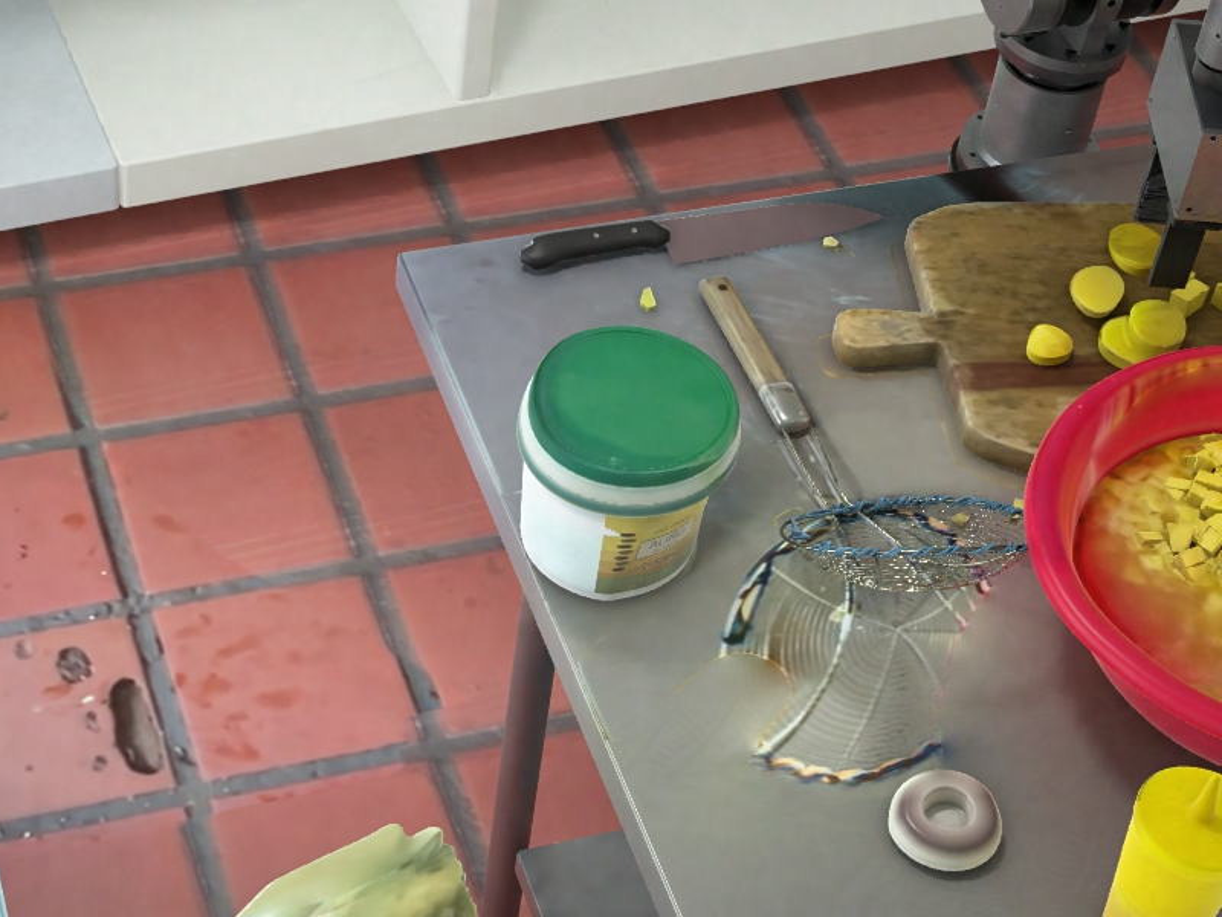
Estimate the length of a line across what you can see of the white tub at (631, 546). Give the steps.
True span ≈ 12.8 cm
Opposite edges: (522, 482), (701, 516)
Apparent span = √((701 - 522)² + (516 - 482)²) = 182 px
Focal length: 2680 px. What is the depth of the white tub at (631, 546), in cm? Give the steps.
Depth = focal length · true span / apparent span = 2680 · 12.8 / 182 = 188.5 cm
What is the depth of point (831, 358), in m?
2.108
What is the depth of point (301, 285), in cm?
343.5
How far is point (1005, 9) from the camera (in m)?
2.407
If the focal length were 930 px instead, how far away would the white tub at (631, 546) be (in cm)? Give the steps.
Depth = focal length · true span / apparent span = 930 · 12.8 / 182 = 65.4 cm
